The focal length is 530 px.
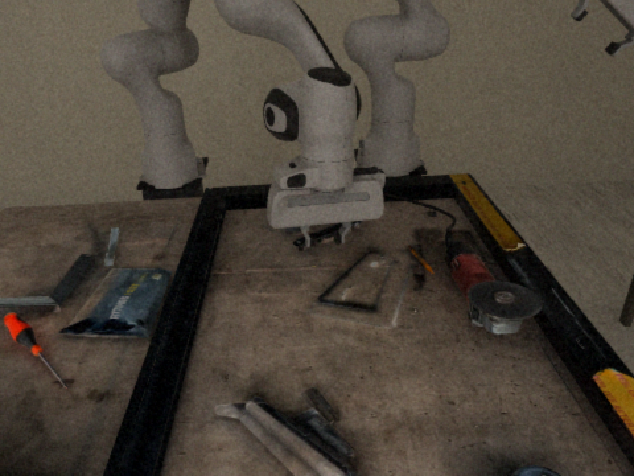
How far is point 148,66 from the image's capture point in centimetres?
122.9

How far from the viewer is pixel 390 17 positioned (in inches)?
49.87

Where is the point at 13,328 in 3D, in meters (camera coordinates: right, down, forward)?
(-0.490, 0.146, 0.825)

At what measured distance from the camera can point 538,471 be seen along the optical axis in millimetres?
594

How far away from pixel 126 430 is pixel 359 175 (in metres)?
0.531

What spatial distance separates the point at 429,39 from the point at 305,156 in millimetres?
608

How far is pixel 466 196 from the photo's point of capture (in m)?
1.226

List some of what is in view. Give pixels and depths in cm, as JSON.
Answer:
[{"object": "red angle grinder", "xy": [478, 290], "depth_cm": 83.1}, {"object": "large steel square", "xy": [60, 291], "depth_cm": 95.8}, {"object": "orange handled screwdriver", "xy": [19, 336], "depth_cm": 81.6}]

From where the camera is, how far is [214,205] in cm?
121.6

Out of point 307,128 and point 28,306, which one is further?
point 28,306

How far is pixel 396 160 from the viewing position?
1.401 meters

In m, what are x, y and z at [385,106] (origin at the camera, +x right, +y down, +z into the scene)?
(0.168, -0.328, 1.345)

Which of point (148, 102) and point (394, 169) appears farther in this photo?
point (394, 169)

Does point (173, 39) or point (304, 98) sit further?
point (173, 39)

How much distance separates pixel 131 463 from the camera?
1.981 ft

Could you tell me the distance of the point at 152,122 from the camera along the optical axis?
1310mm

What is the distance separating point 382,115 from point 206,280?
25.76 inches

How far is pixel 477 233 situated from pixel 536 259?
167 millimetres
